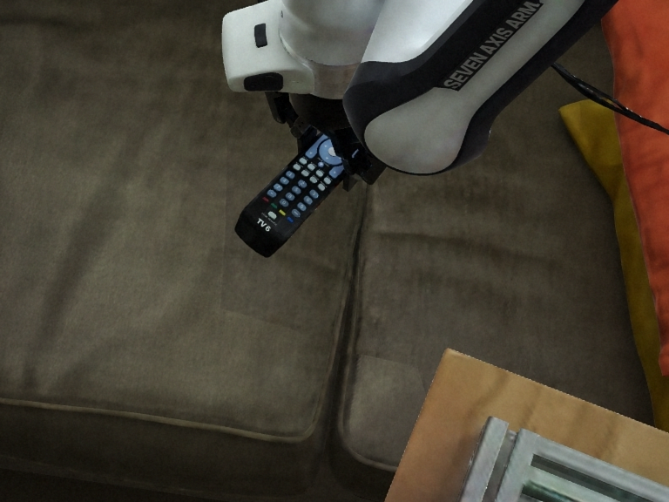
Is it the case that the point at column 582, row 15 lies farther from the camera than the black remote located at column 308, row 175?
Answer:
no
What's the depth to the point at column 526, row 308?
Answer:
Roughly 1.185 metres from the viewpoint.
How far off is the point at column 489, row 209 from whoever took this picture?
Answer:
That's 1.233 metres.
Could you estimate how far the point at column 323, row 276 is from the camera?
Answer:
It's about 1.198 metres away.
